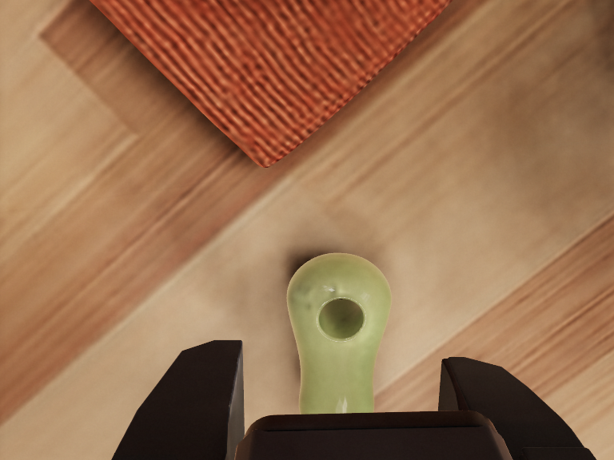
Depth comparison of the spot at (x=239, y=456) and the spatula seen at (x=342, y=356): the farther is the spatula seen at (x=342, y=356).
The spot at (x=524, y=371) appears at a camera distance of 17.2 centimeters.
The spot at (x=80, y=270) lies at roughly 16.2 centimeters from the camera.
